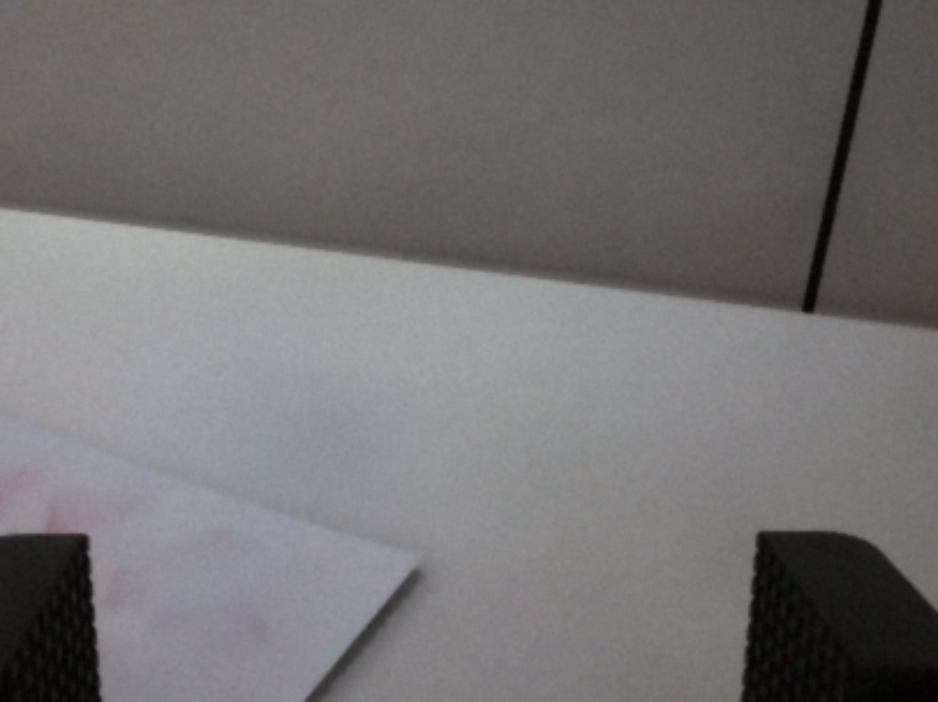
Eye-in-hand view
The fingertips would draw even with pixel (x=698, y=393) after a forward move of 0.280 metres.
Counting only the direction the gripper points, pixel (x=437, y=287) is ahead of the jaw tips by 0.358 metres.
To bring the tool in line with pixel (x=437, y=287), nudge it right.
